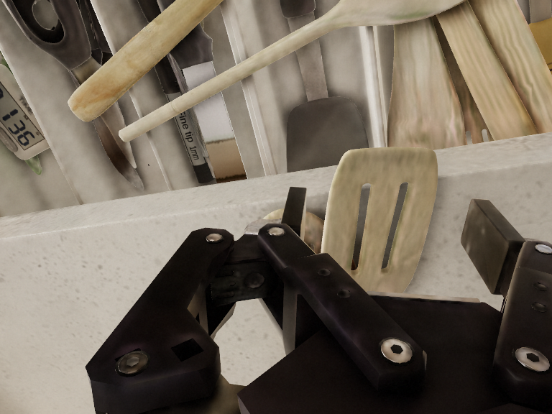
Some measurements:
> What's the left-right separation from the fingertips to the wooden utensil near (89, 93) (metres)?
0.213 metres left
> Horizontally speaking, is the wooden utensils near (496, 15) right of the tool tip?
yes
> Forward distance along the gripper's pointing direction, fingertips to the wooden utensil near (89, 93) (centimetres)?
approx. 15.1 centimetres
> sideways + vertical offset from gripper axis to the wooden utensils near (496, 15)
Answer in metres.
0.087 metres right; 0.078 metres up
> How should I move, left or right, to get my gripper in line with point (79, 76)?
left
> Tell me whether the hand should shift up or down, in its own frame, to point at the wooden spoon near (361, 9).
up
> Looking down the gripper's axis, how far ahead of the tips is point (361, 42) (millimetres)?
approx. 184 millimetres
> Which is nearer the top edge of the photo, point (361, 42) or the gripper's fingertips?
point (361, 42)
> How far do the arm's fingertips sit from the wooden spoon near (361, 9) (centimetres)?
approx. 15.9 centimetres
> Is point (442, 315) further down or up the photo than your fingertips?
down
